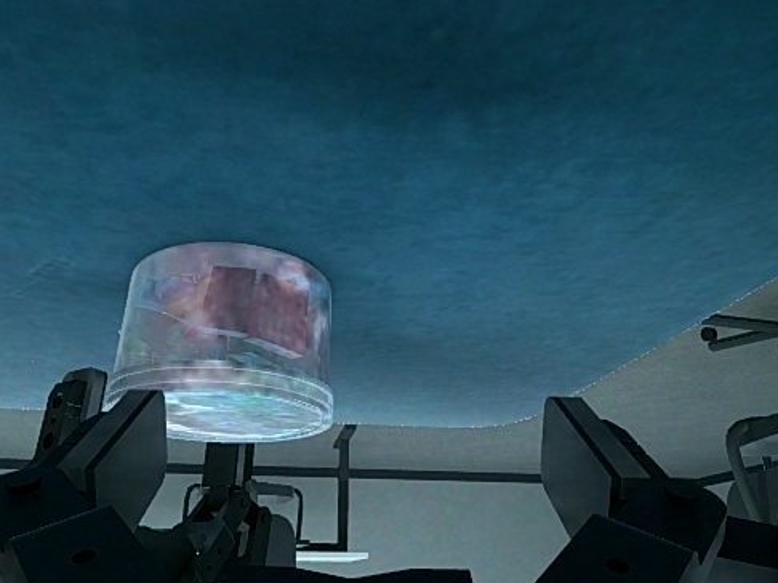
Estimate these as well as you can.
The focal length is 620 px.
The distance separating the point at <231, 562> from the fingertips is 21.7 centimetres.
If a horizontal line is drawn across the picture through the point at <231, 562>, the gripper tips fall above it.
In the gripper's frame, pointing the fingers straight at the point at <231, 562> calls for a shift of 6.4 centimetres left and 14.6 centimetres down.
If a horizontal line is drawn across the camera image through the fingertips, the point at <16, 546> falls below it.
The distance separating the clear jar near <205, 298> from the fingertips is 12.6 centimetres.
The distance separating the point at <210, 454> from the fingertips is 21.1 centimetres.
